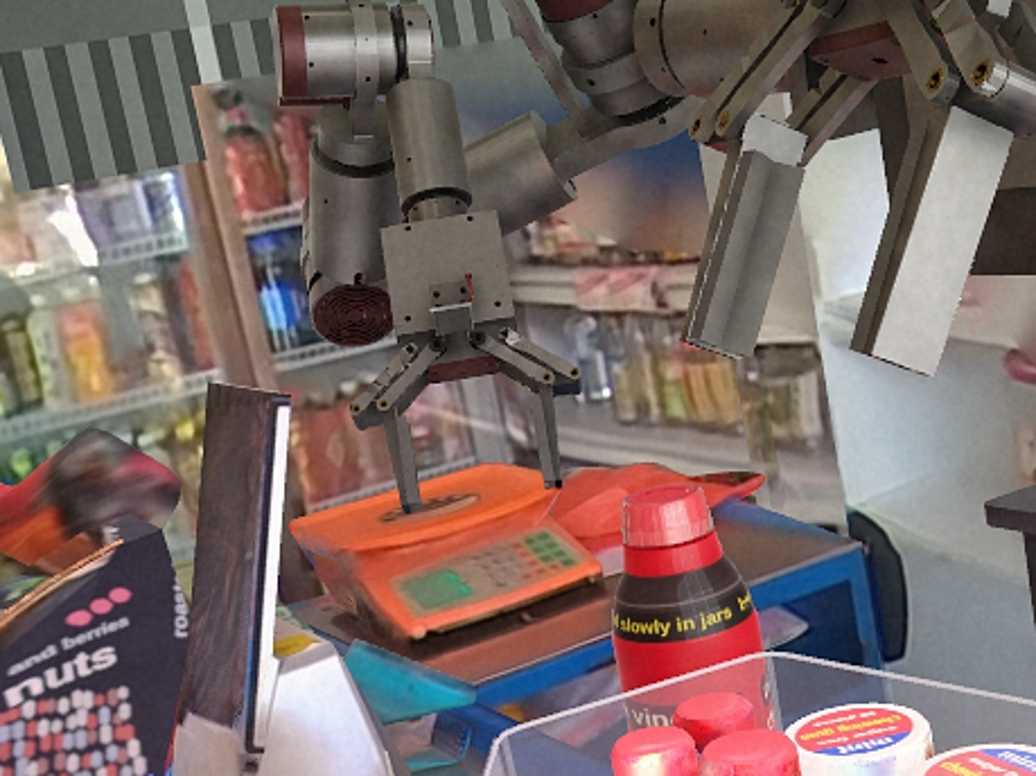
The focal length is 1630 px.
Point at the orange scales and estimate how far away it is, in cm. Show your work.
Pixel: (454, 549)
Edge pixels: (332, 597), (554, 519)
Size in pixels = sqrt((554 - 332)**2 + (597 - 519)**2) = 235 px
True size ~ 28.5 cm
Depth = focal length * true size / size in pixels = 1630 * 28.5 / 235 = 197.7 cm
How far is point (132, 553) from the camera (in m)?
1.42
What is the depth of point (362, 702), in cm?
119.6
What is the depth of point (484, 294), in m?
1.09
